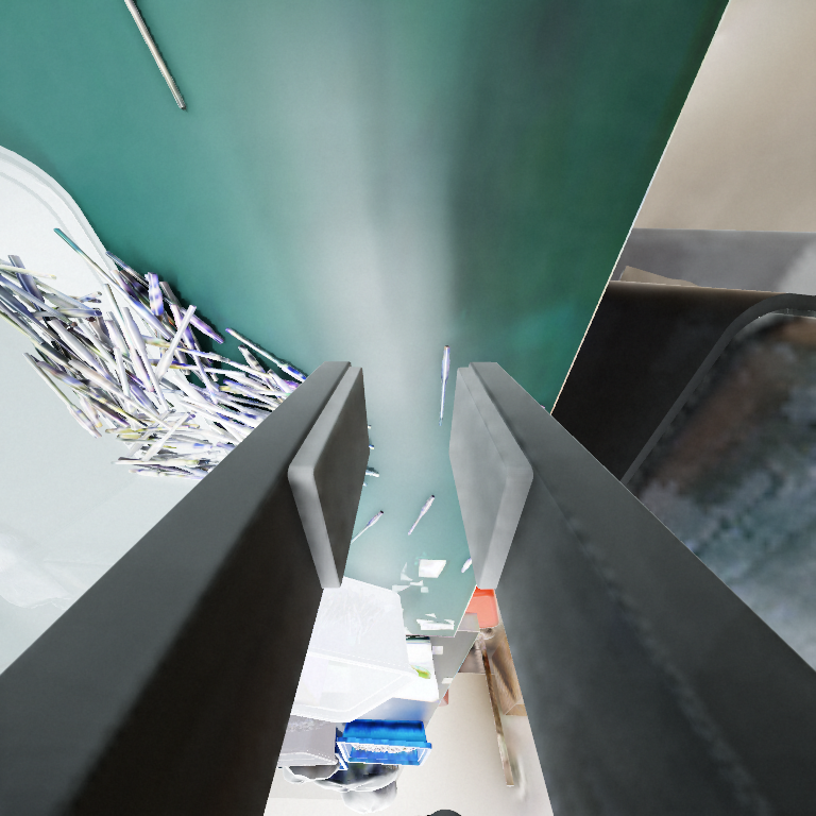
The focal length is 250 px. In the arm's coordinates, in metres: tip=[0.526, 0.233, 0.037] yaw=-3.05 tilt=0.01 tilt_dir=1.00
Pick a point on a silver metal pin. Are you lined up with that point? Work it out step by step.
Silver metal pin: at (158, 57)
Where the gripper would land: (410, 339)
Error right in the image: about -0.086 m
Error up in the image: about 0.097 m
Image right, in the arm's axes = (cos(yaw), sin(yaw)) = (cos(-3.05), sin(-3.05)) = (-0.996, -0.091)
Image up, in the arm's axes = (-sin(yaw), cos(yaw)) = (0.091, -0.996)
Move = error right * image right + error up * image up = -0.086 * (-0.996, -0.091) + 0.097 * (0.091, -0.996) = (0.094, -0.089) m
Goal = tip + move = (0.526, 0.233) + (0.094, -0.089) = (0.620, 0.144) m
Length of the move = sqrt(0.094^2 + (-0.089)^2) = 0.129 m
Lined up (within 0.02 m)? 0.129 >= 0.02, so no
